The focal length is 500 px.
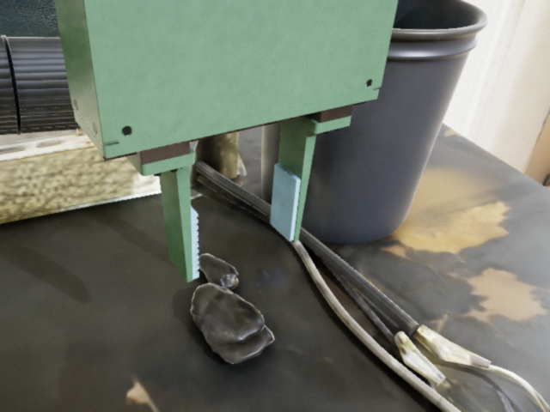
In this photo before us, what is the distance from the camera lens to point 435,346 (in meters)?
0.333

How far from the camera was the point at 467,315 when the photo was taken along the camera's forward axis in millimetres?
381

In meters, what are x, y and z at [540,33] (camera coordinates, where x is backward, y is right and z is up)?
(-1.253, 0.671, 0.438)

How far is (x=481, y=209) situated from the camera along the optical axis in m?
0.506

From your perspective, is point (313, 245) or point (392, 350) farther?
point (313, 245)

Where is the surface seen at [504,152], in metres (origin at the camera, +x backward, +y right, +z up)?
(-1.467, 0.679, 0.159)

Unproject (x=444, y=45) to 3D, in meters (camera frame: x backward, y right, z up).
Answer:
(-0.344, 0.118, 0.112)

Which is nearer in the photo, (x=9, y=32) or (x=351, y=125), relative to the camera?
(x=351, y=125)

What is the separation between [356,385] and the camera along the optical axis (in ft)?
1.056

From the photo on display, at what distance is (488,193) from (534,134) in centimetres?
112.3

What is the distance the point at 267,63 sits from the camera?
221mm

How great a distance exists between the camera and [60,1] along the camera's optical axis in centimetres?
19.1

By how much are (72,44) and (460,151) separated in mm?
519

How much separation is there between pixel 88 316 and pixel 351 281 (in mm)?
197

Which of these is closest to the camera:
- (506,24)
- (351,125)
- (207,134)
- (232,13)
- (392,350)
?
(232,13)

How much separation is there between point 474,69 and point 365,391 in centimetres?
116.0

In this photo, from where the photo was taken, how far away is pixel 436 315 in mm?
379

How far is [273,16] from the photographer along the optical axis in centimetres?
21.1

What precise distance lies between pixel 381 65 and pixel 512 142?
136.2 centimetres

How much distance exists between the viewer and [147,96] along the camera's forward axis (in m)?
0.196

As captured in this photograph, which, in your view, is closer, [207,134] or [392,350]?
[207,134]

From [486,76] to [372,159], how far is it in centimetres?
106.0

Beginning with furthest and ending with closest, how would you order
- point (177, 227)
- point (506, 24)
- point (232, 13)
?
point (506, 24), point (177, 227), point (232, 13)
